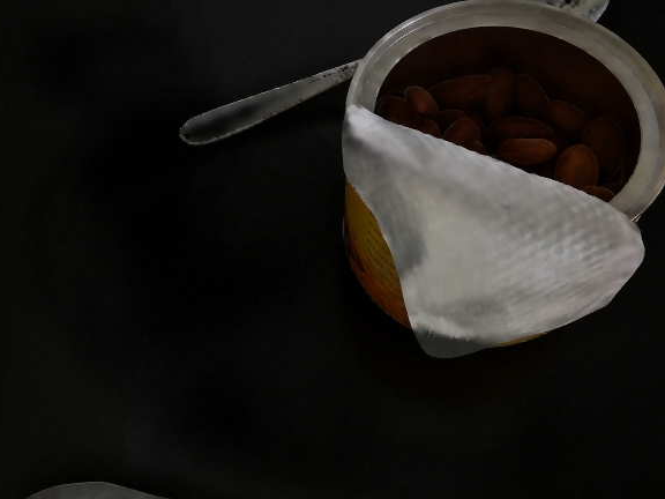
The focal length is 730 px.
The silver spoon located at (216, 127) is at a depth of 268 mm.
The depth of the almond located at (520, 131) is 222 mm.
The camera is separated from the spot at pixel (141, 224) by 252 mm.
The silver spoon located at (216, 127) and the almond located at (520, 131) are 109 mm apart.
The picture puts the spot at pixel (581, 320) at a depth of 235 mm.
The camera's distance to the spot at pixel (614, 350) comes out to 230 mm.
